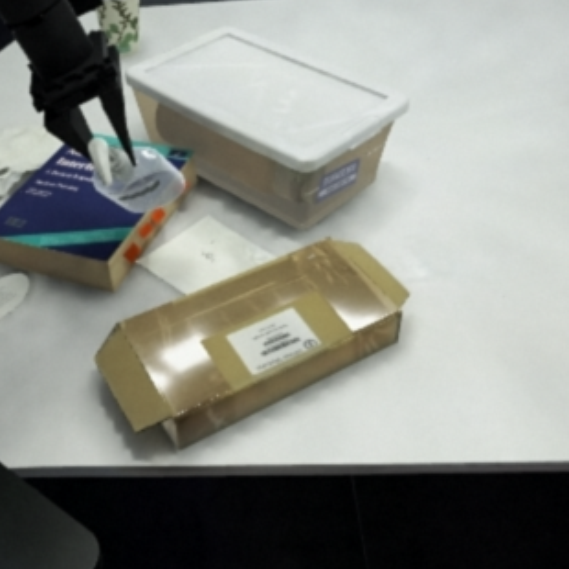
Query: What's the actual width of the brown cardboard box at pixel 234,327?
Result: 13.5 cm
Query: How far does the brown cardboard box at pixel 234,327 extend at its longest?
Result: 30.9 cm
